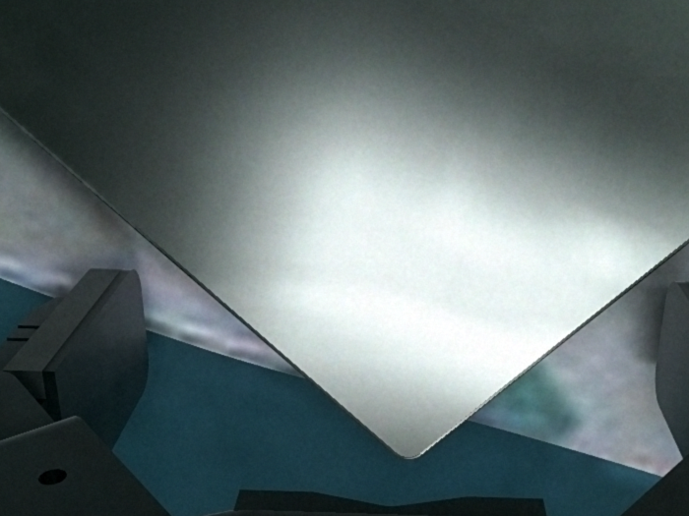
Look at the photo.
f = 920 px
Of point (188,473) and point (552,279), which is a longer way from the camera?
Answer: It would be point (188,473).
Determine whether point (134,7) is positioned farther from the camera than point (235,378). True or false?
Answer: false
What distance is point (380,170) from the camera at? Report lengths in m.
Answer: 0.130 meters from the camera.
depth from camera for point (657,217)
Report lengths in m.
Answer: Roughly 0.129 meters.
